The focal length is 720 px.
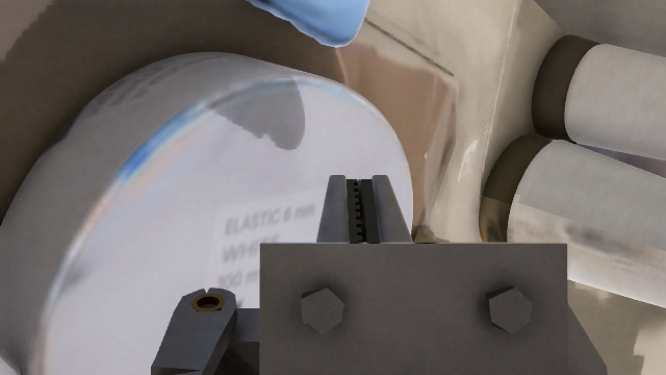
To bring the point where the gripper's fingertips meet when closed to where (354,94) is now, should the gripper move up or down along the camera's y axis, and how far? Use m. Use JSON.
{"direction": "up", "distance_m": 0.038}

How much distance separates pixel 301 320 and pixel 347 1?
0.17 metres

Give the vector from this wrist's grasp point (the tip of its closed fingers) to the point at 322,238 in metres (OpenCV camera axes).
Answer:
(-0.010, 0.004, -0.037)

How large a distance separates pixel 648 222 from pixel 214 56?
226 mm

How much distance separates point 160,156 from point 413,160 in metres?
0.17

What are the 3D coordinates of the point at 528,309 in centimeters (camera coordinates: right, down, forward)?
(1.7, 1.0, 6.1)

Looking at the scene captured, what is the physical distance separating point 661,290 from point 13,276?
11.21 inches

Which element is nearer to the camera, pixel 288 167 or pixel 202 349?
pixel 202 349

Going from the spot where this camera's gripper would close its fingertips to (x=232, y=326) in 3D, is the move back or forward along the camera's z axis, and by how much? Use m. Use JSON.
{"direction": "back", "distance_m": 0.073}

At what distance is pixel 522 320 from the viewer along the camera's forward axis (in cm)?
6.1

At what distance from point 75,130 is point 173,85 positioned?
3.0 centimetres

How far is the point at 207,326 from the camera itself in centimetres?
12.1

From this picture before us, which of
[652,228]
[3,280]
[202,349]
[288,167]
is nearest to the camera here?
[202,349]

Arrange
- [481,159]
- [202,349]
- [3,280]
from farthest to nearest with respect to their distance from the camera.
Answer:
[481,159] → [3,280] → [202,349]

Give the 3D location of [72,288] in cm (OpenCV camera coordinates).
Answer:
(-6.6, 2.6, 18.3)

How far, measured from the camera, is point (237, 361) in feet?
0.41

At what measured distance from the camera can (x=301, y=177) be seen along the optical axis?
0.752 ft

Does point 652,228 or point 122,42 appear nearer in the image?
point 122,42

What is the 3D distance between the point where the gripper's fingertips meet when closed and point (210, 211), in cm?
4.3

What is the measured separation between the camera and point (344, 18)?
224 mm

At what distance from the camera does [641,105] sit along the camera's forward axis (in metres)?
0.36

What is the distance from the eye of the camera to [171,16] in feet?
0.73

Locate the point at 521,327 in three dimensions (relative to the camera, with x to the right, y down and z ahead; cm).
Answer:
(1.7, 1.2, 6.3)

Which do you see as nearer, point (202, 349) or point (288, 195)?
point (202, 349)

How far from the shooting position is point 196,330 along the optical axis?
119 millimetres

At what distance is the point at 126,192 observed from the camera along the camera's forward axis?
7.27 inches

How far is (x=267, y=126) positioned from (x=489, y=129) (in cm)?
19.7
